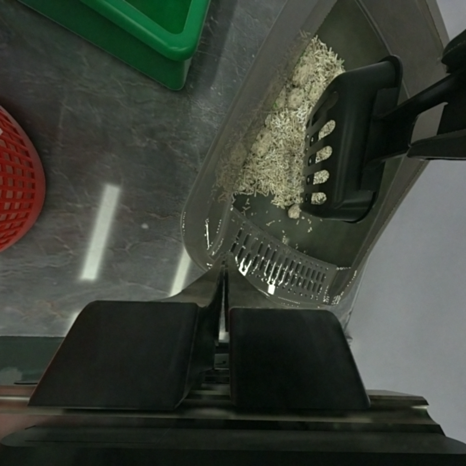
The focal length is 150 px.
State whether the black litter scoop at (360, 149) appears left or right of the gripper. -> Right
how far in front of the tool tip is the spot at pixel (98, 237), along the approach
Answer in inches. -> 1.2 in
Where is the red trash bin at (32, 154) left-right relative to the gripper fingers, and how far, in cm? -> Left 17.9 cm
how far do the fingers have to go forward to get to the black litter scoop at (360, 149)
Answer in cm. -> 2.6 cm
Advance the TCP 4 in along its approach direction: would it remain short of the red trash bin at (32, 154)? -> Nope
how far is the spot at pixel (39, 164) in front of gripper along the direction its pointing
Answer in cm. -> 6.5 cm
